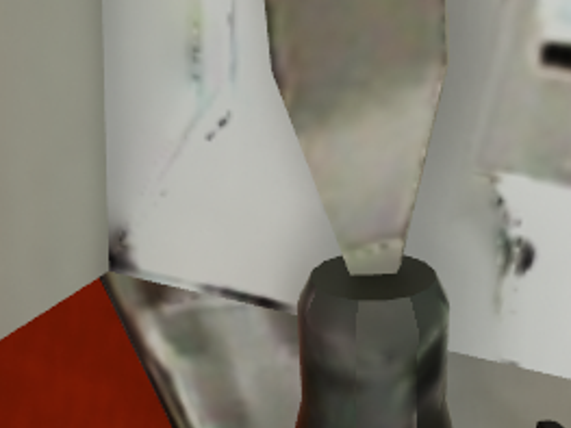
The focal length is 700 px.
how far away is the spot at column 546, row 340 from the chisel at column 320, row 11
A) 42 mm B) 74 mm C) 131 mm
B)
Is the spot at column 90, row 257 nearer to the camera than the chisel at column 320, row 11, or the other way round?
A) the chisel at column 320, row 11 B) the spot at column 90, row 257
A)
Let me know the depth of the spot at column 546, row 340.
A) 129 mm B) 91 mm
A)
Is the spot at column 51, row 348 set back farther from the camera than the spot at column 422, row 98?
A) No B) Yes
B)
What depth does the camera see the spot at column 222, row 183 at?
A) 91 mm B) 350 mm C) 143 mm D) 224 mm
C)
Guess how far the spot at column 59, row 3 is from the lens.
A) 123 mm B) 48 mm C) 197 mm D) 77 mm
A)
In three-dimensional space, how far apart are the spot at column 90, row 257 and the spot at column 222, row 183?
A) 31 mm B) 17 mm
A)
